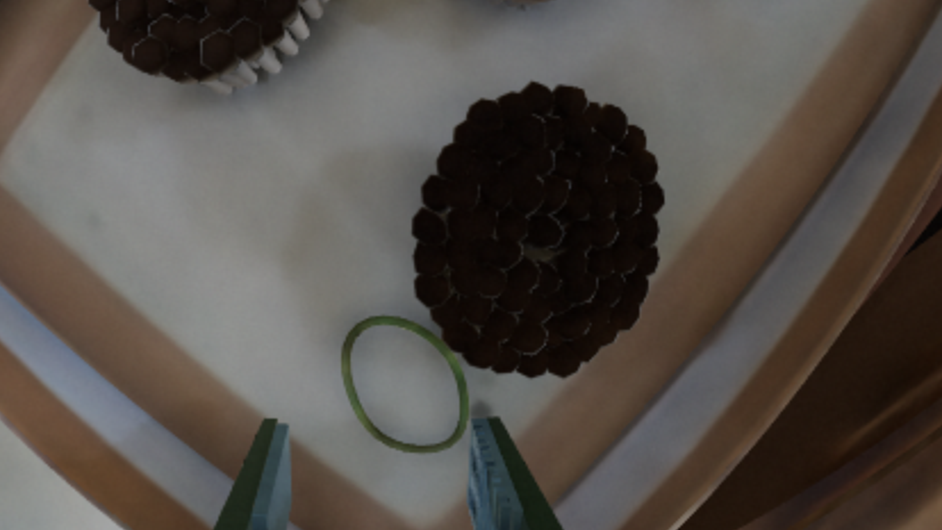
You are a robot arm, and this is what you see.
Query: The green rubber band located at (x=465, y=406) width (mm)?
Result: 36
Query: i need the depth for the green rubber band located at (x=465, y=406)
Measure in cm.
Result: 21.4
